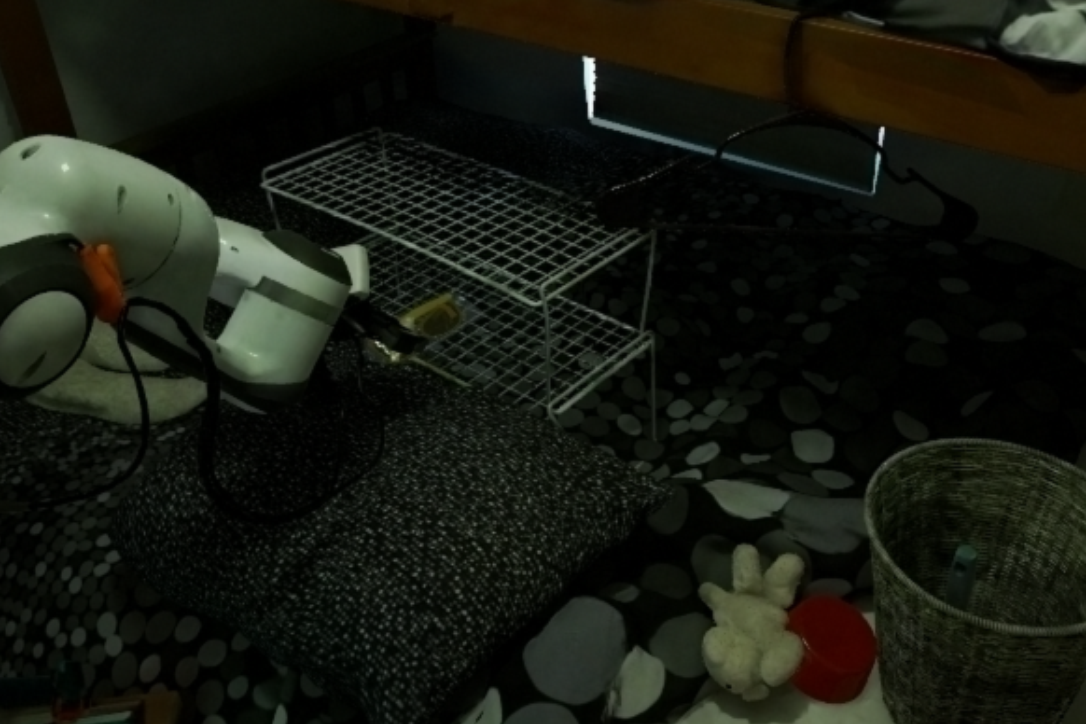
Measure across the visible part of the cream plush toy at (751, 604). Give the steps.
True size ≈ 17.3 cm
Edges: (751, 545), (751, 701)
Size in the image = 701 − 545 = 156 px
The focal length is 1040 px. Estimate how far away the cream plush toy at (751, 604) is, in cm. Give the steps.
Depth = focal length × true size ÷ size in the image = 1040 × 17.3 ÷ 156 = 115.3 cm
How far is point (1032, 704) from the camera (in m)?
1.044
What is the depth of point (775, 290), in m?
1.963
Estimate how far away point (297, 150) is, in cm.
237.4
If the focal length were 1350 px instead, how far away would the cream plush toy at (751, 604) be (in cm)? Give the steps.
Depth = focal length × true size ÷ size in the image = 1350 × 17.3 ÷ 156 = 149.7 cm
